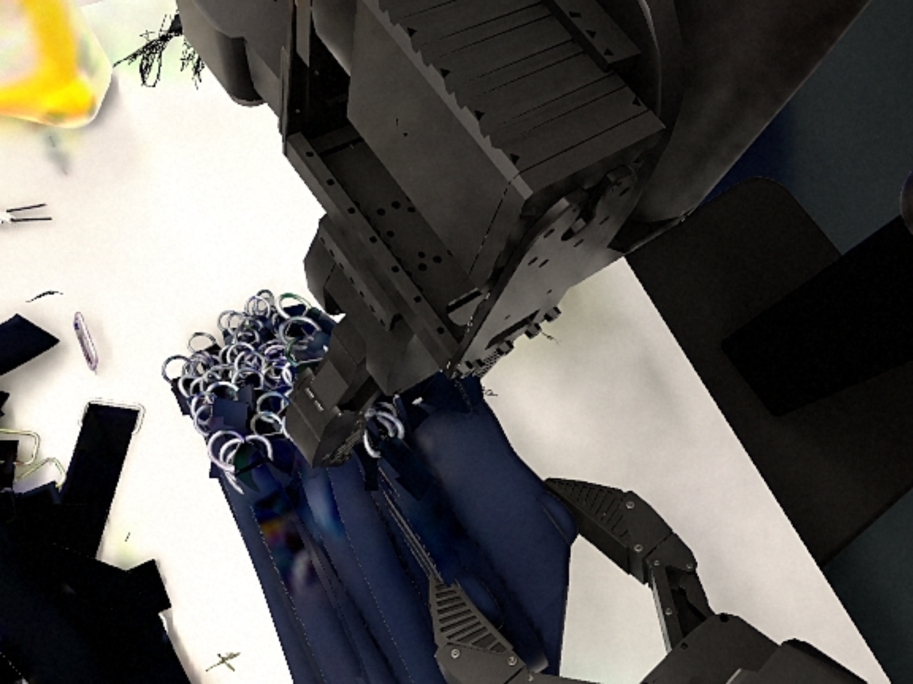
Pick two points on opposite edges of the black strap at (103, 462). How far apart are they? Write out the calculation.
Real span ~ 3.9 cm
Edges: (73, 452), (121, 469)
Span in pixels = sqrt((121 - 73)**2 + (469 - 452)**2) = 51 px
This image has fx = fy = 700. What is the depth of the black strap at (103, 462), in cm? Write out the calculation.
Depth = focal length * real span / span in pixels = 700 * 3.9 / 51 = 53.5 cm
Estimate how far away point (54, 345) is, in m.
0.546
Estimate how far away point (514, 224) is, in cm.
14.6
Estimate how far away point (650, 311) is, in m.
0.659
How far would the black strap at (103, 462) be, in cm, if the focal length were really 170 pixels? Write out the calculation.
Depth = focal length * real span / span in pixels = 170 * 3.9 / 51 = 13.0 cm
